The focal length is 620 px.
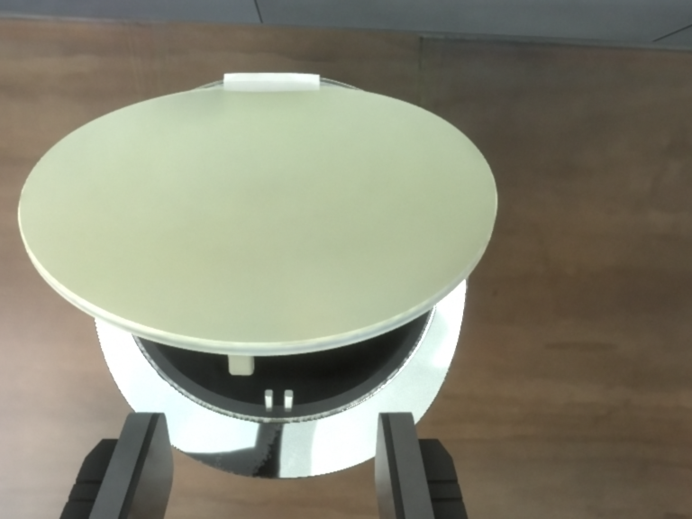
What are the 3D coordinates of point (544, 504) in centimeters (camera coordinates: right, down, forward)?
(11.7, 14.5, 37.3)

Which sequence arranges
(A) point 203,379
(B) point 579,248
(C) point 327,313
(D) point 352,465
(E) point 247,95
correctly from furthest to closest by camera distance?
(B) point 579,248 → (A) point 203,379 → (D) point 352,465 → (E) point 247,95 → (C) point 327,313

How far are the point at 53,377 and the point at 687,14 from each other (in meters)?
0.56

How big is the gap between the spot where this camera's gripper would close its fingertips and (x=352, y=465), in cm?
9.8

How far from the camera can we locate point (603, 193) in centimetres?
35.2

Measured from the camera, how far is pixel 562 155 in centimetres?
34.8

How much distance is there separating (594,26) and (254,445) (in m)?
0.54

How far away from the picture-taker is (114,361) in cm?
20.0

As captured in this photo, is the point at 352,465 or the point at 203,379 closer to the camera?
the point at 352,465

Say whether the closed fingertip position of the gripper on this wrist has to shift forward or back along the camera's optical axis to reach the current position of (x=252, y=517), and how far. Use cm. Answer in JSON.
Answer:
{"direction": "forward", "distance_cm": 23.3}

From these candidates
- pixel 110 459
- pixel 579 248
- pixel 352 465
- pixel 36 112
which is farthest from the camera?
pixel 579 248

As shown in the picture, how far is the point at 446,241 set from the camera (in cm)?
11.5

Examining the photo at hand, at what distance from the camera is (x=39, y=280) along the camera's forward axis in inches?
13.37

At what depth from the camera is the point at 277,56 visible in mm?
332

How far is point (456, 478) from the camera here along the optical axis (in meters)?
0.12

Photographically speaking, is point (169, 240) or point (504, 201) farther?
point (504, 201)

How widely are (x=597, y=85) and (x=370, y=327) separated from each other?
29.9 centimetres

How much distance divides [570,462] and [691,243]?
14.3 cm

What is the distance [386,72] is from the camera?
1.105ft

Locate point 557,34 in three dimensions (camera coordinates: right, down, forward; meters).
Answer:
(0.212, -0.226, 0.634)

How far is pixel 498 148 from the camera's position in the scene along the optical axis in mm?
345

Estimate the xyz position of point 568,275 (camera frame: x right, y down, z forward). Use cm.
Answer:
(12.5, 0.9, 35.7)

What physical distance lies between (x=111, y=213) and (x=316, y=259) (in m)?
0.04

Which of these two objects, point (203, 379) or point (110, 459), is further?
point (203, 379)

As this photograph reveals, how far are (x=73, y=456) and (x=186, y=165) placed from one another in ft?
0.95

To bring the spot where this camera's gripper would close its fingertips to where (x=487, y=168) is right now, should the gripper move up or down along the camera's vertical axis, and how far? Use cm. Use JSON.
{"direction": "up", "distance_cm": 6.2}

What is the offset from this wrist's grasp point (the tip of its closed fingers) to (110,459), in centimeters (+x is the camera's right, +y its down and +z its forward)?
(-3.1, -0.3, -1.1)
